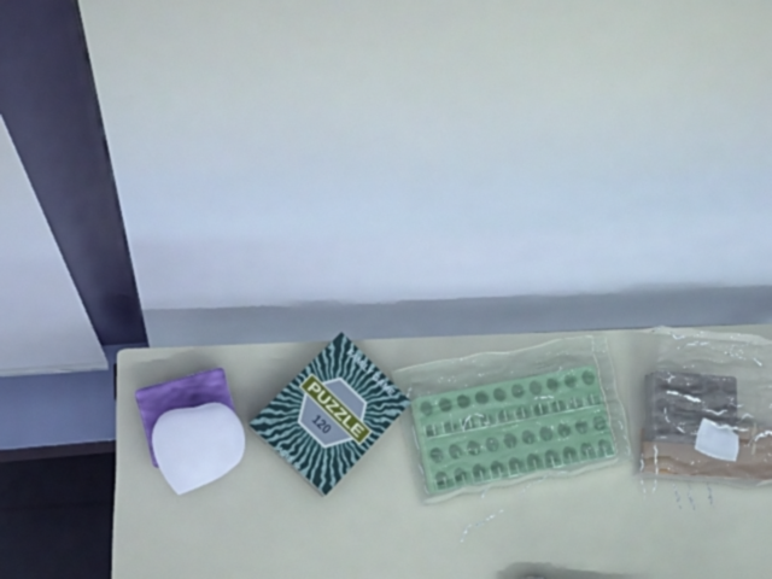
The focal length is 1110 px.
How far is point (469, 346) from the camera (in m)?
1.566
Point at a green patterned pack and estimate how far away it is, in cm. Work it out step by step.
Position in the image: (521, 432)
Endpoints: (406, 439), (618, 396)
Apparent span = sqrt((618 - 406)**2 + (439 - 396)**2) = 216 px
True span ~ 31.3 cm
Depth = focal length * true span / apparent span = 1110 * 31.3 / 216 = 160.8 cm
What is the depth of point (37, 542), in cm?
211.1
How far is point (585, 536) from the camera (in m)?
1.529
